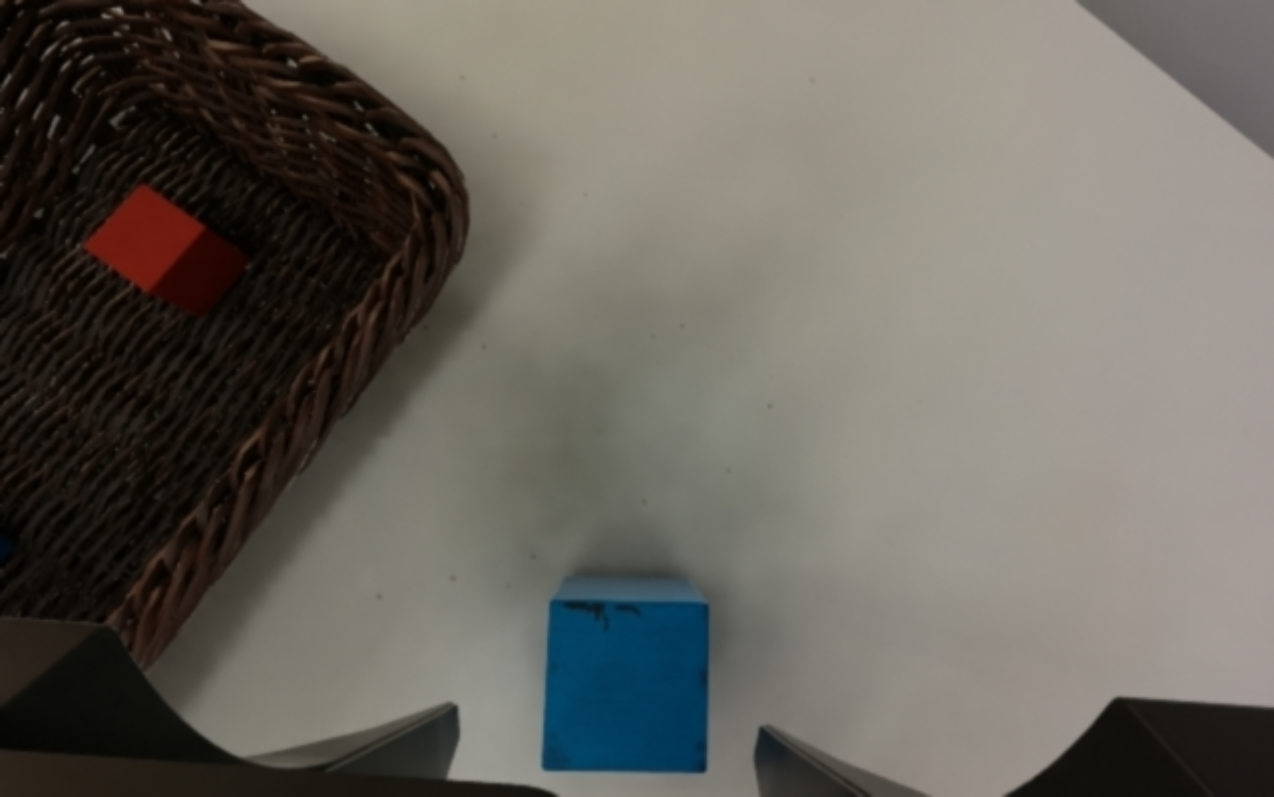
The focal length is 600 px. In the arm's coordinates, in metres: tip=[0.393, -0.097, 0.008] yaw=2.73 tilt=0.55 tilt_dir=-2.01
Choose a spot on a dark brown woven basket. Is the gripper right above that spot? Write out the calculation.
Dark brown woven basket: pixel (357, 351)
Spot straight below the gripper: (609, 679)
Offset right in the picture ~ -0.082 m
Offset up in the picture ~ 0.092 m
Picture right, in the arm's axes = (cos(yaw), sin(yaw)) = (cos(2.73), sin(2.73)) = (-0.916, 0.400)
Picture up, in the arm's axes = (-sin(yaw), cos(yaw)) = (-0.400, -0.916)
Move = offset right * picture right + offset up * picture up = -0.082 * (-0.916, 0.400) + 0.092 * (-0.400, -0.916) = (0.038, -0.117) m
Target = tip + move = (0.393, -0.097) + (0.038, -0.117) = (0.431, -0.214) m
Length of the move = sqrt(0.038**2 + (-0.117)**2) = 0.123 m
Lined up (within 0.02 m)? 0.123 >= 0.02, so no
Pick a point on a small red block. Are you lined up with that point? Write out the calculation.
Small red block: pixel (142, 222)
Spot straight below the gripper: (609, 679)
Offset right in the picture ~ -0.171 m
Offset up in the picture ~ 0.136 m
Picture right, in the arm's axes = (cos(yaw), sin(yaw)) = (cos(2.73), sin(2.73)) = (-0.916, 0.400)
Picture up, in the arm's axes = (-sin(yaw), cos(yaw)) = (-0.400, -0.916)
Move = offset right * picture right + offset up * picture up = -0.171 * (-0.916, 0.400) + 0.136 * (-0.400, -0.916) = (0.102, -0.193) m
Target = tip + move = (0.393, -0.097) + (0.102, -0.193) = (0.495, -0.290) m
Length of the move = sqrt(0.102**2 + (-0.193)**2) = 0.218 m
Lined up (within 0.02 m)? 0.218 >= 0.02, so no
